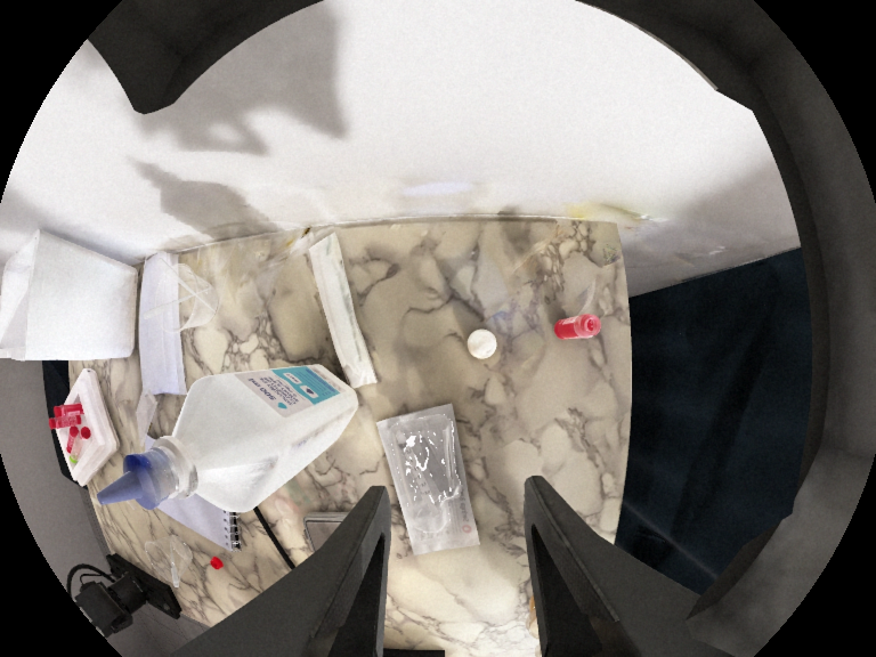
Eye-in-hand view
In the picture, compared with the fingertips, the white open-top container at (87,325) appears higher.
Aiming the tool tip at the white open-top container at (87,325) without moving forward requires 405 mm left and 13 mm up.
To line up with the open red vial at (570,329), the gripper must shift right.
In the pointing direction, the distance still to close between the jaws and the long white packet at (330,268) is 210 mm.
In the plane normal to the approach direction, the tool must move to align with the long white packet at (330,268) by 106 mm left and 30 mm up.
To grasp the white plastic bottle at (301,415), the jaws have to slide left.
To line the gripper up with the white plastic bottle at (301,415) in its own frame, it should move 79 mm left and 18 mm down.
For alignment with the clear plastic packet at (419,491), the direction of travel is left.
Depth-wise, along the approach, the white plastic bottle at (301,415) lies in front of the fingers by 60 mm.
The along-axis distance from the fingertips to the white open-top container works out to 115 mm.
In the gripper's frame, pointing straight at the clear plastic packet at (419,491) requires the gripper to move down.
